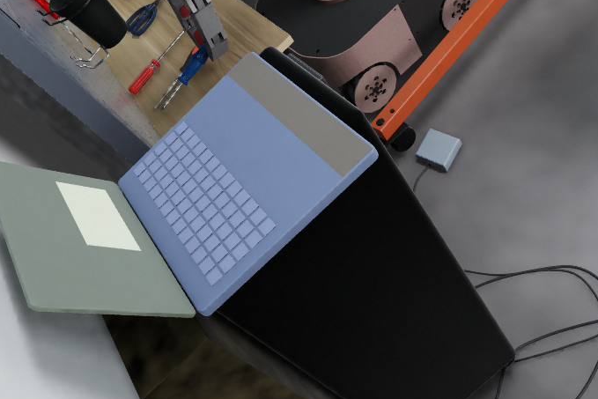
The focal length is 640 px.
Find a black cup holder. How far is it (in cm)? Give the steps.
Location: (94, 24)
Opposite edges: (85, 6), (122, 39)
Size in the image = √((122 - 85)² + (39 - 6)²) = 50 px
Physical size ≈ 9.0 cm
Distance from the camera = focal length · physical size / size in the image = 640 · 9.0 / 50 = 115.2 cm
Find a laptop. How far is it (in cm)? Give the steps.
Location: (277, 166)
Opposite edges: (158, 250), (316, 102)
Size in the image = √((316 - 158)² + (250 - 102)²) = 216 px
Physical size ≈ 24.5 cm
Distance from the camera = focal length · physical size / size in the image = 640 · 24.5 / 216 = 72.6 cm
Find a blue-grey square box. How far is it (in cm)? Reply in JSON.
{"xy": [436, 147], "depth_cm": 161.5}
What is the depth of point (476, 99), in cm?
165.0
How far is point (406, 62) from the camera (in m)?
1.733
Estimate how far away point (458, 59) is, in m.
1.746
